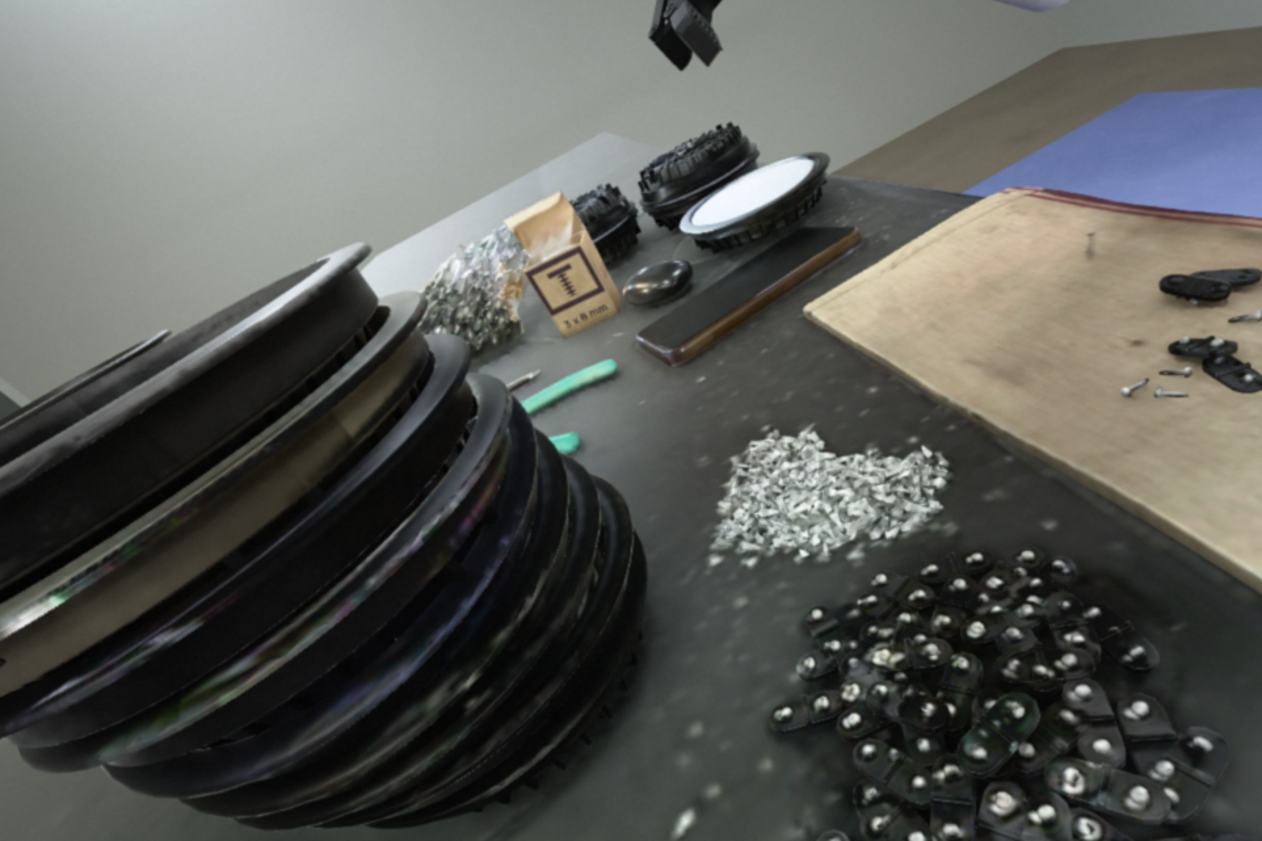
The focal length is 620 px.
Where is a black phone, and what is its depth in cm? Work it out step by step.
Position in the image: (783, 277)
Endpoints: (650, 354), (847, 227)
Size in the image = √((847 − 650)² + (354 − 227)²) = 234 px
Physical size ≈ 16.9 cm
Depth = focal length × physical size ÷ size in the image = 620 × 16.9 ÷ 234 = 44.8 cm
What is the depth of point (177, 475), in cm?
10.6
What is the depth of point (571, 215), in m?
0.53
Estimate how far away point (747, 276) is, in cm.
45.5
